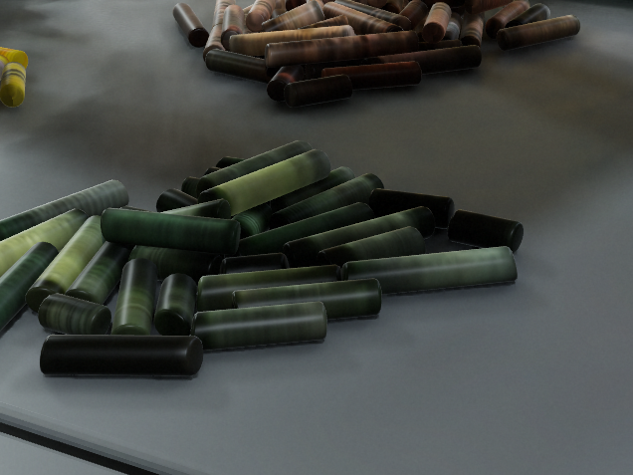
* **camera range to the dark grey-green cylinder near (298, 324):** 25.6 cm
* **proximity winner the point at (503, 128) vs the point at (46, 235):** the point at (46, 235)
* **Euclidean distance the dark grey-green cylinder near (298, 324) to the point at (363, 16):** 21.7 cm
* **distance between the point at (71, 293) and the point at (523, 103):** 18.6 cm
